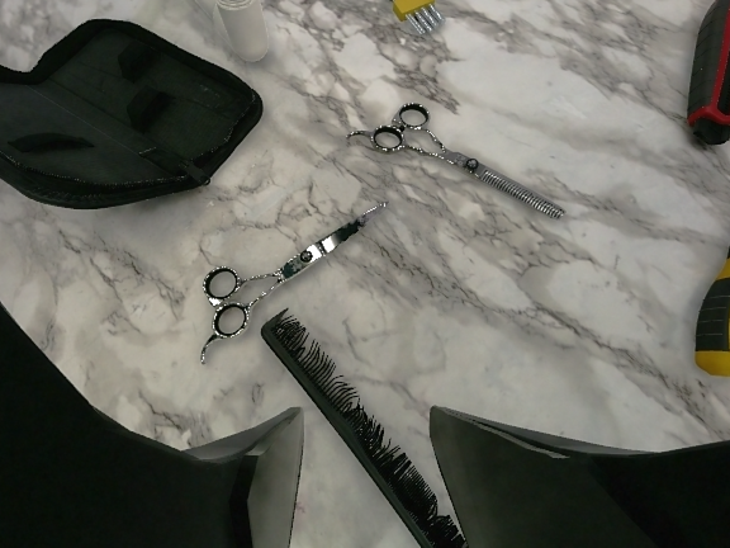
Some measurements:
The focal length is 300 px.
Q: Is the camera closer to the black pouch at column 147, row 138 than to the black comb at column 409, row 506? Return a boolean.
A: false
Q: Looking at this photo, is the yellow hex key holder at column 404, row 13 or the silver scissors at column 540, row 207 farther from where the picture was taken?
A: Between the yellow hex key holder at column 404, row 13 and the silver scissors at column 540, row 207, the one lying at greater depth is the yellow hex key holder.
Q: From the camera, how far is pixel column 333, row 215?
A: Judging by eye, pixel column 333, row 215 is 22.5 cm from the camera.
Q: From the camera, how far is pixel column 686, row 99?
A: The depth of pixel column 686, row 99 is 25.9 cm.
